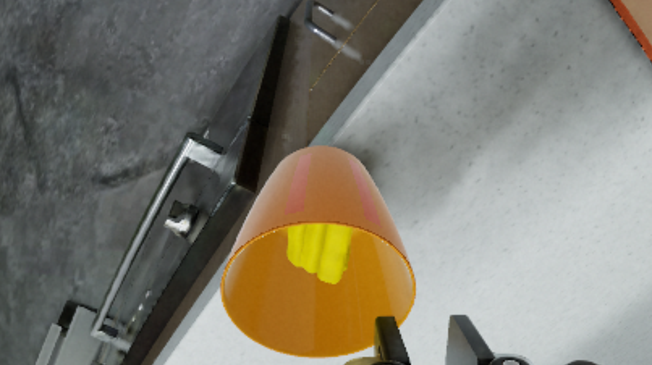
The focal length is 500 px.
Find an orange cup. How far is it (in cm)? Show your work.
Position in the image: (293, 325)
Edges: (283, 353), (371, 177)
Span in the image = sqrt((371 - 283)**2 + (353 - 177)**2) = 197 px
Real span ~ 8.8 cm
Distance from the camera = focal length * real span / span in the image = 500 * 8.8 / 197 = 22.3 cm
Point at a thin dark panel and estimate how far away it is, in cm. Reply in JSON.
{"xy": [269, 58], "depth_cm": 66.3}
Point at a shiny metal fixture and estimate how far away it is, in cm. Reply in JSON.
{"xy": [180, 226], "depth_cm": 50.5}
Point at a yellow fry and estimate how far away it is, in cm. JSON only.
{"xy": [309, 259], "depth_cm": 23.8}
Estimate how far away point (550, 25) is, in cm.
19.6
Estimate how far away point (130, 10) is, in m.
0.974
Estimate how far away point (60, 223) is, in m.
1.378
